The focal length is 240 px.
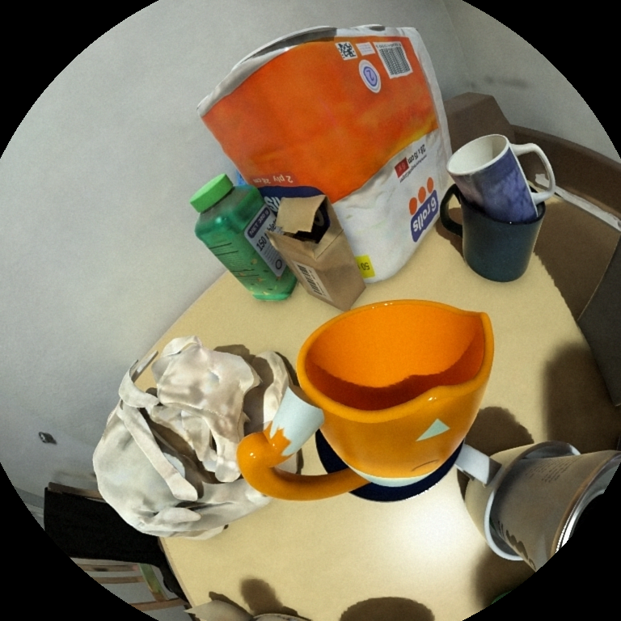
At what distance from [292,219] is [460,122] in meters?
0.658

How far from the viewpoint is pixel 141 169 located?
0.305 m

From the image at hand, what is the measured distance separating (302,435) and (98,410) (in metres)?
0.793

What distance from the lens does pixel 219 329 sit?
0.392 meters

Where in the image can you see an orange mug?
(416, 373)

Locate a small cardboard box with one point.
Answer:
(339, 280)

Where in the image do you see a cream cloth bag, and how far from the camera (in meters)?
[203,428], 0.202 meters

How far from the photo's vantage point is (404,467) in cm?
7.3

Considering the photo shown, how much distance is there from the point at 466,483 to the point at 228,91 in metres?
0.406

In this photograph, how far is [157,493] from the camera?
0.129m

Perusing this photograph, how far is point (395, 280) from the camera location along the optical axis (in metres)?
0.292

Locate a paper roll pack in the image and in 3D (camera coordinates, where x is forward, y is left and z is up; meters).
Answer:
(311, 98), at (0.134, -0.001, 0.166)

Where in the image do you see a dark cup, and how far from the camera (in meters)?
(484, 249), 0.202 meters

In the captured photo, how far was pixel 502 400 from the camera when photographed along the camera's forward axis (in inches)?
6.29

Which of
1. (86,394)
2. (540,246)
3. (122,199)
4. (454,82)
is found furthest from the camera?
(454,82)

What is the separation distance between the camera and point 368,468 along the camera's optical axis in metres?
0.081

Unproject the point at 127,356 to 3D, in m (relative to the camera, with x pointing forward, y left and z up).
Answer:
(0.469, 0.462, -0.115)

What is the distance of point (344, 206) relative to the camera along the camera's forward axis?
0.217m

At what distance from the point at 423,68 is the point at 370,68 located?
131 mm

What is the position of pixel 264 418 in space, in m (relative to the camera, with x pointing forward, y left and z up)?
(0.238, 0.051, -0.117)

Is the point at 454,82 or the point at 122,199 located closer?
the point at 122,199

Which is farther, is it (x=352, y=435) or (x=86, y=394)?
(x=86, y=394)
